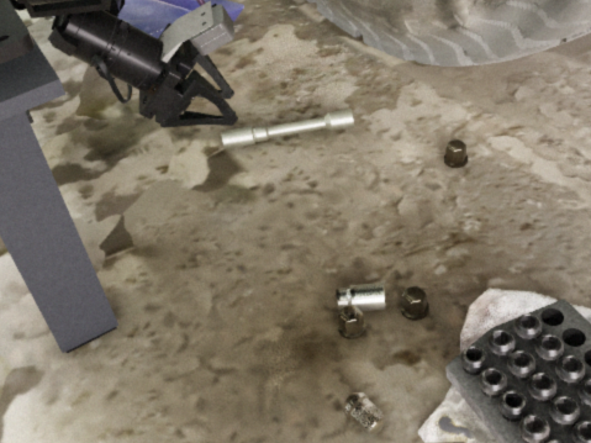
How far from the silver socket extension bar @ <334, 116> is the surface at <338, 425>? I need it in centimeters.
Answer: about 38.3 cm
What's the distance to the surface at <91, 75> from the camera position? I need it in centimeters.
Answer: about 109.1 cm
i need the depth for the silver socket extension bar @ <334, 116>
I need it in centimeters.
Answer: about 92.3 cm
Measure the straight-line distance from the surface at <10, 10> to the surface at <528, 416>. I need it in centimeters.
Answer: about 46.0 cm
I need to know: is the surface at <148, 436> nearer the camera than the surface at <158, 77> is? Answer yes or no.
Answer: yes
Depth-wise, the surface at <338, 425> or the surface at <10, 10>: which comes first?
Answer: the surface at <10, 10>
Of the surface at <528, 416> and the surface at <420, 352>, which one is farther from the camera?
Answer: the surface at <420, 352>
Distance between the surface at <420, 352> and the surface at <148, 436> please
I need it in centimeters.
Answer: about 24.0 cm
